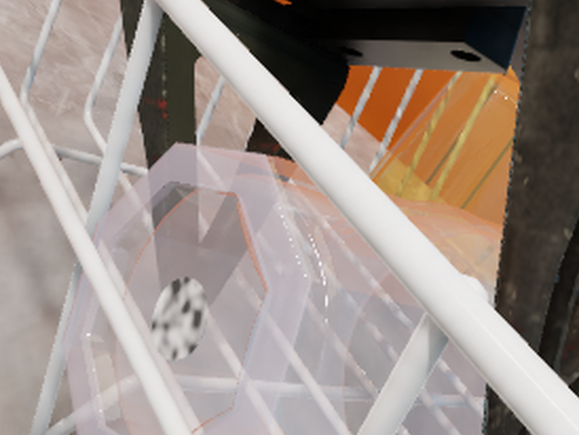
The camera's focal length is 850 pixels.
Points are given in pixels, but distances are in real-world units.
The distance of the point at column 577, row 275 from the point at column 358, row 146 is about 491 millimeters.
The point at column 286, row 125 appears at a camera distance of 109 millimeters.
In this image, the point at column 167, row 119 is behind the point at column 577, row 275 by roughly 66 millimeters.
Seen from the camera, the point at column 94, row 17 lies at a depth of 528 millimeters.
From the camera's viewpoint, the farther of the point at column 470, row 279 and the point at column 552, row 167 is the point at column 552, row 167.
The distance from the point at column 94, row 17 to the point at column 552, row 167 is 452 millimeters.
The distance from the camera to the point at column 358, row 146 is 615 millimeters.
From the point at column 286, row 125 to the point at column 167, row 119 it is 89 millimeters.
